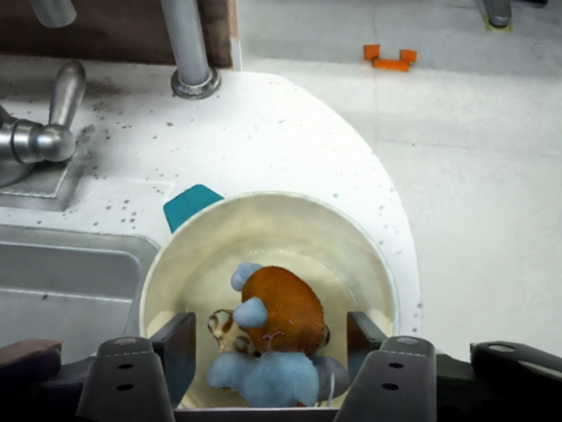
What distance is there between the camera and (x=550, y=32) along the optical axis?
4.367 feet

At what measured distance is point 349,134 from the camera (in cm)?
33.0

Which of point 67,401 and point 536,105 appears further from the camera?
point 536,105

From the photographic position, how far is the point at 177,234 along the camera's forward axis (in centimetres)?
21.2

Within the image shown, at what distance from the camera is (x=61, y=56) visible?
374 mm

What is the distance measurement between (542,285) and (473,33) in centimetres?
86.5

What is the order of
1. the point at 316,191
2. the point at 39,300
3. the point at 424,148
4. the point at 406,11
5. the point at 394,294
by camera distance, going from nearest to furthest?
the point at 394,294 < the point at 316,191 < the point at 39,300 < the point at 424,148 < the point at 406,11

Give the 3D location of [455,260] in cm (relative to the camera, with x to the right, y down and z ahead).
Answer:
(38.4, 10.9, 89.5)

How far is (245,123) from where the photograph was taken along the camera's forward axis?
0.335m

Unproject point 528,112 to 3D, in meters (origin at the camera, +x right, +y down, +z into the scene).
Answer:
(0.692, -0.277, 1.138)

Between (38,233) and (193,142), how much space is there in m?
0.127

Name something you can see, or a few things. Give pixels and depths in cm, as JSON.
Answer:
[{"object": "tap lever", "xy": [58, 136], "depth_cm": 25.9}, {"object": "orange bracket", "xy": [405, 60], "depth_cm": 122.4}, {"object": "plush toy", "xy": [287, 360], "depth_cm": 17.3}]

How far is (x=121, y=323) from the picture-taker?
12.37 inches

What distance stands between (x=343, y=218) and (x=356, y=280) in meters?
0.050

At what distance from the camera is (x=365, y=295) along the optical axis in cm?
24.0

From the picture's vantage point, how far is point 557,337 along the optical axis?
0.810 metres

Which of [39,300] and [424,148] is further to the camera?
[424,148]

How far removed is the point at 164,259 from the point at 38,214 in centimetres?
13.7
